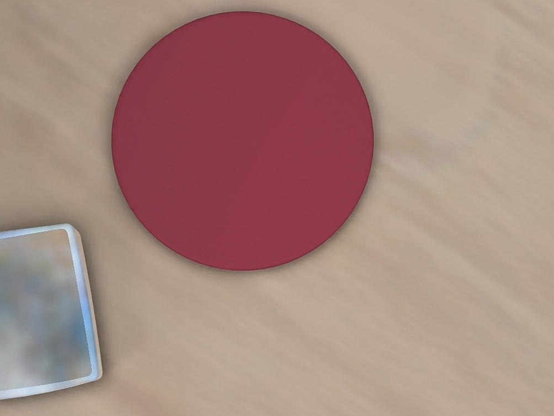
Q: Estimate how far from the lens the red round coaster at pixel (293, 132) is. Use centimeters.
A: The scene depth at the red round coaster at pixel (293, 132) is 36.7 cm.
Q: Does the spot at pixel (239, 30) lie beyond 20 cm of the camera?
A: Yes
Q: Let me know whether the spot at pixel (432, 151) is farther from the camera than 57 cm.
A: No
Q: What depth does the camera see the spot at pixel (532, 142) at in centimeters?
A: Looking through the camera, the spot at pixel (532, 142) is about 37.4 cm away.
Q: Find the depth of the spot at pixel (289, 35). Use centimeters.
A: Looking through the camera, the spot at pixel (289, 35) is about 37.1 cm away.
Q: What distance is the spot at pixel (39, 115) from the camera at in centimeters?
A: The spot at pixel (39, 115) sits 37.2 cm from the camera.
